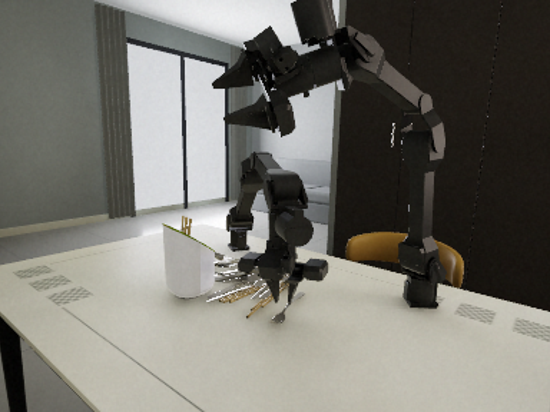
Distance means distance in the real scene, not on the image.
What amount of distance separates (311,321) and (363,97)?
1.74 m

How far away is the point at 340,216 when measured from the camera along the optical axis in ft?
7.71

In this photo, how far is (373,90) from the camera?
2095mm

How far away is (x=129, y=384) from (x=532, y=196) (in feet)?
6.11

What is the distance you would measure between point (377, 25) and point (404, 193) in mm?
999

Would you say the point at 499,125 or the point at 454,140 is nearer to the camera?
the point at 499,125

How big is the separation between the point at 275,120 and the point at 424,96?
33.2 centimetres

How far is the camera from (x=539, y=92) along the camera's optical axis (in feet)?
5.19

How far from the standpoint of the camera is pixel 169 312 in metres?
0.77

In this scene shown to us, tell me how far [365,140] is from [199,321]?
1726mm

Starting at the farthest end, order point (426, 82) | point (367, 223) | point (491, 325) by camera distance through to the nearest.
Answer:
point (367, 223), point (426, 82), point (491, 325)

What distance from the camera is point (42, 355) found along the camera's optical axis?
624 mm

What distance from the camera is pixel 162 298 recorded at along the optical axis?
0.84m

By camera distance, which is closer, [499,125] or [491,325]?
[491,325]

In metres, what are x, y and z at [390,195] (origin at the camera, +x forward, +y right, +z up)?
(2.108, 0.703, 0.065)

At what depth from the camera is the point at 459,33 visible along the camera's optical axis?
1.76 metres

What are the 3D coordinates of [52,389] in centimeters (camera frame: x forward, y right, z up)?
(161.7, -98.5, -81.8)

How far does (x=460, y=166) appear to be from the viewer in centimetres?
183.8

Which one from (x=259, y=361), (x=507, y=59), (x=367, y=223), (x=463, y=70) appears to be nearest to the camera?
(x=259, y=361)

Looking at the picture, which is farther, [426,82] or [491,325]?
[426,82]

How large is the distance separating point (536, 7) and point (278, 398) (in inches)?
77.68

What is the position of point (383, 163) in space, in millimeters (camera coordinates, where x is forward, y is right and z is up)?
(2112, 660, 256)

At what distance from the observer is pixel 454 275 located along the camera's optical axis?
4.355 ft
